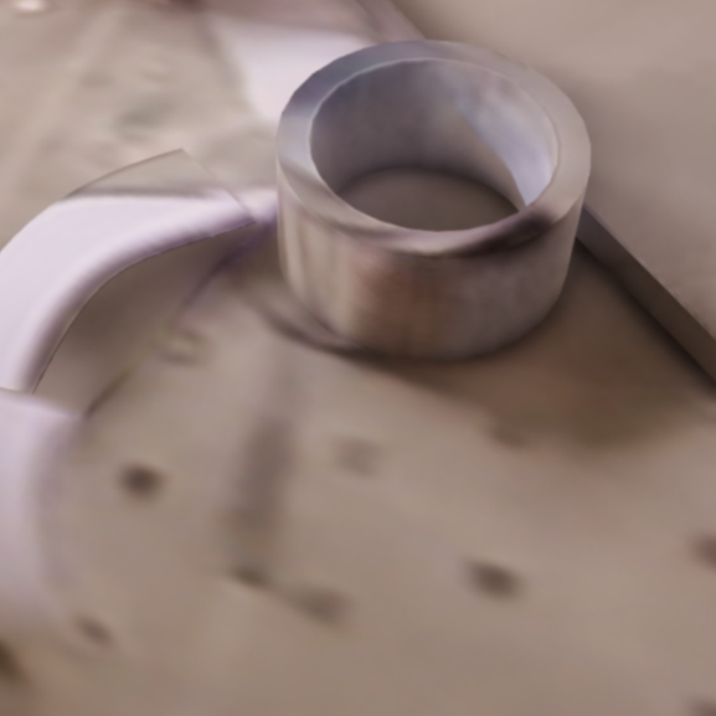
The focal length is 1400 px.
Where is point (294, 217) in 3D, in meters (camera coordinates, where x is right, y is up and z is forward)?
(-0.019, 0.042, 0.420)

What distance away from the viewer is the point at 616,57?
0.503 meters

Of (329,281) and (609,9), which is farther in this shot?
(609,9)

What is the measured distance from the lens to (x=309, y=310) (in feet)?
1.454

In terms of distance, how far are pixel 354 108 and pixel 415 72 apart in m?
0.023

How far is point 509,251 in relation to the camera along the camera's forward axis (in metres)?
0.402

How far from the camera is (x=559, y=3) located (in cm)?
52.2

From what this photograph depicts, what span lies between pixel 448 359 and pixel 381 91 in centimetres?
9.2

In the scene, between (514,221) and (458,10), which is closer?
(514,221)

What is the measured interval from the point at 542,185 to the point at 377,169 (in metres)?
0.063

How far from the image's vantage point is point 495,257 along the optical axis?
40.3 centimetres

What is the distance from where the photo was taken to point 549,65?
500mm

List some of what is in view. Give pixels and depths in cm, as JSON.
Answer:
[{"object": "silver tape roll", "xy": [417, 125], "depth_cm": 47.3}]

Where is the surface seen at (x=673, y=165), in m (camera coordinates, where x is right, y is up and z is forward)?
(0.105, 0.064, 0.470)

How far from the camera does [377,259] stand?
40.4 centimetres

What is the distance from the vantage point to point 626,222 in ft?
1.482

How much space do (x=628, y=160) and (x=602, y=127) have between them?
0.018m
